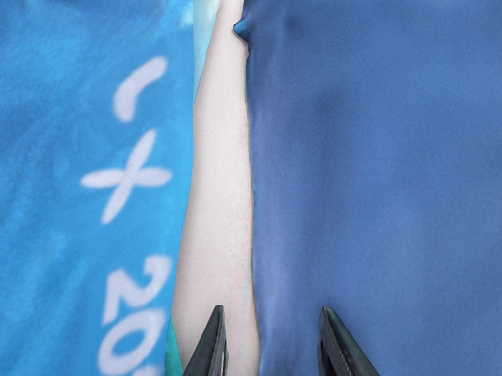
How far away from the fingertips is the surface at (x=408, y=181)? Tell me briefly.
Distance from the fingertips to the surface at (x=408, y=181): 10.2 centimeters.
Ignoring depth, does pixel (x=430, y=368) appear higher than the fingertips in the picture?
No.
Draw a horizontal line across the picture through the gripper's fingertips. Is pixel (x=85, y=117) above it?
Yes.
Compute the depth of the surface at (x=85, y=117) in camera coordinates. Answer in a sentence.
Along the camera's viewing axis, the surface at (x=85, y=117) is 11.4 centimeters out.
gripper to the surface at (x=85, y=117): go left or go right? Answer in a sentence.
With respect to the fingers, the surface at (x=85, y=117) is located on the left.
